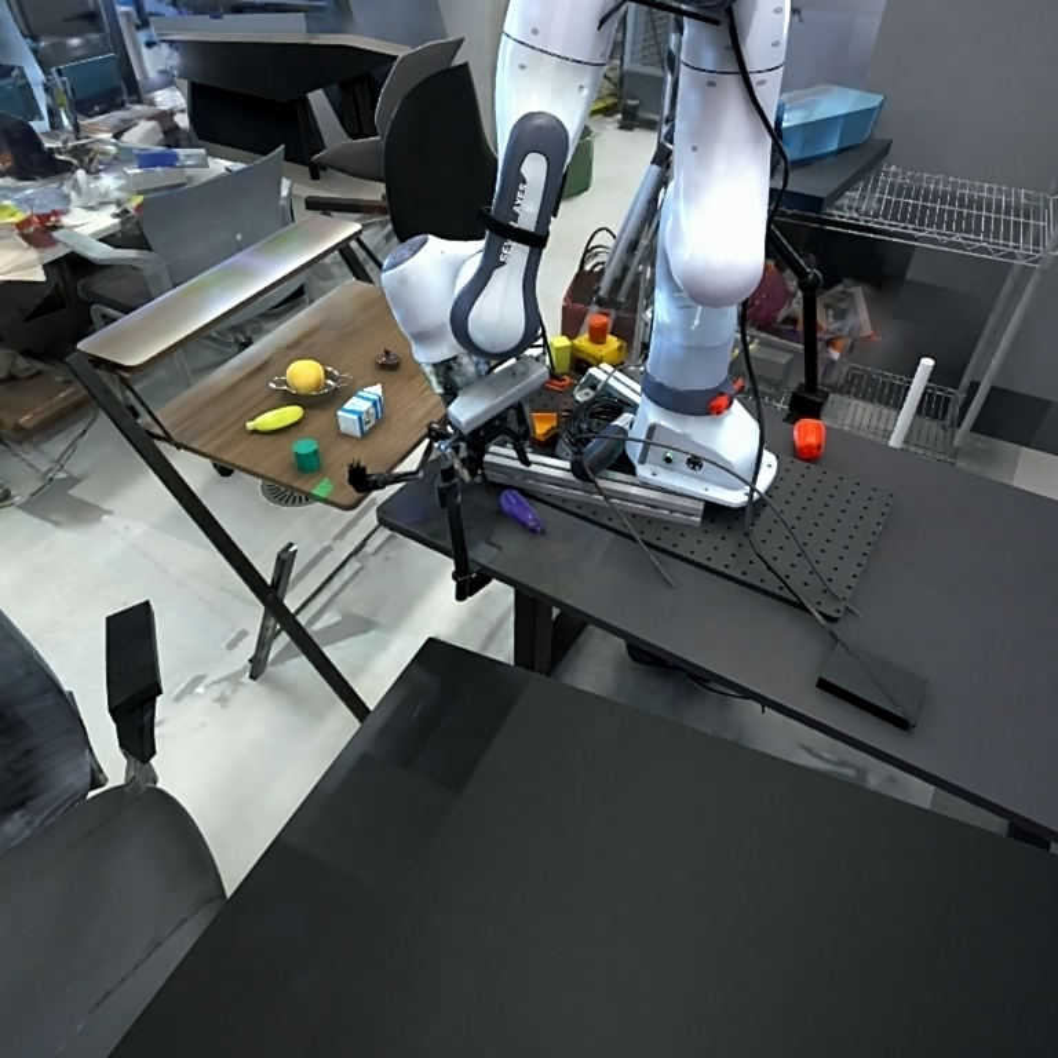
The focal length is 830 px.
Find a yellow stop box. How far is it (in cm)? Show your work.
Location: (594, 342)
Edge pixels: (570, 343), (626, 347)
Size in the image = √((626 - 570)² + (347 - 343)²) = 56 px
Real size ≈ 10.2 cm
Distance from the camera = focal length × real size / size in the image = 830 × 10.2 / 56 = 151.2 cm
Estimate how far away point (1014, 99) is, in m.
2.084
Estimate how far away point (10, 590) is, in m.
2.066
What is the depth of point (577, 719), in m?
0.991
